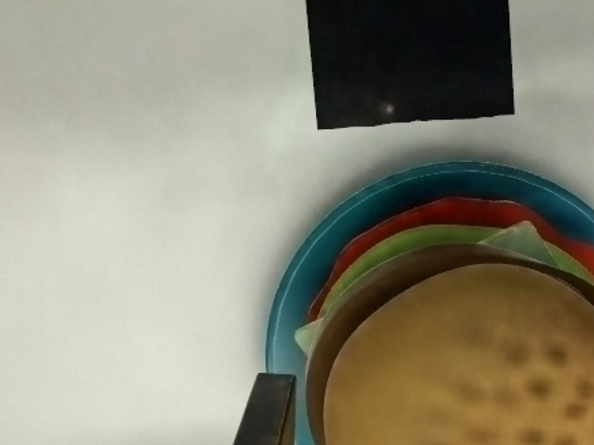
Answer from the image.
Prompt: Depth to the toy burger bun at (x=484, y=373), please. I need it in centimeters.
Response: 16.0 centimeters

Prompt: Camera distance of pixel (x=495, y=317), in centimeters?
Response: 16.2 centimeters

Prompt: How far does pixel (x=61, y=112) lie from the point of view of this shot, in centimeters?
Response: 22.0 centimeters

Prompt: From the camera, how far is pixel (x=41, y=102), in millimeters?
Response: 220 millimeters

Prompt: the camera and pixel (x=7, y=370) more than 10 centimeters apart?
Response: Yes

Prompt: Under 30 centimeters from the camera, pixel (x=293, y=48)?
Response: Yes

